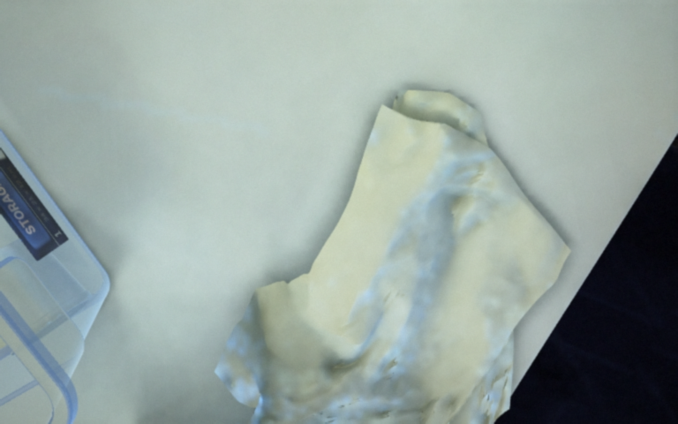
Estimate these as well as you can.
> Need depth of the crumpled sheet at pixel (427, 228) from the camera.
30.9cm
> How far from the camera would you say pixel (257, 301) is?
33.3cm
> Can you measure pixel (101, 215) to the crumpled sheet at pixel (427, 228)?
17.7cm
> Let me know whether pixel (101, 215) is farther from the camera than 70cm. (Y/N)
N
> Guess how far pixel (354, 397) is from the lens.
31.6cm
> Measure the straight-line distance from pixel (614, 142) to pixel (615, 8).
6.5cm
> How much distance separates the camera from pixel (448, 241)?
32.4cm
